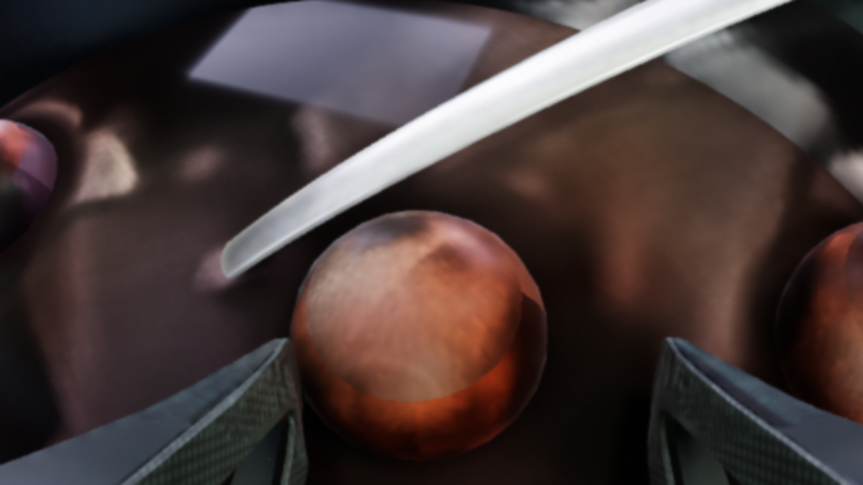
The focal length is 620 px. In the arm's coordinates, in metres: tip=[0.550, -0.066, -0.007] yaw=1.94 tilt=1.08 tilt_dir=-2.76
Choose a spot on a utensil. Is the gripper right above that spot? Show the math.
Utensil: pixel (706, 11)
Where the gripper would land: (473, 398)
Gap right in the image ≈ 0.040 m
Gap up in the image ≈ 0.048 m
Image right, in the arm's axes = (cos(yaw), sin(yaw)) = (cos(1.94), sin(1.94)) = (-0.361, 0.933)
Image up, in the arm's axes = (-sin(yaw), cos(yaw)) = (-0.933, -0.361)
Move = gap right × image right + gap up × image up = 0.040 × (-0.361, 0.933) + 0.048 × (-0.933, -0.361) = (-0.059, 0.020) m
New position = tip + move = (0.550, -0.066) + (-0.059, 0.020) = (0.491, -0.046) m
Distance to move = √((-0.059)² + 0.020²) = 0.062 m
Lined up (within 0.02 m)? 0.062 ≥ 0.02, so no
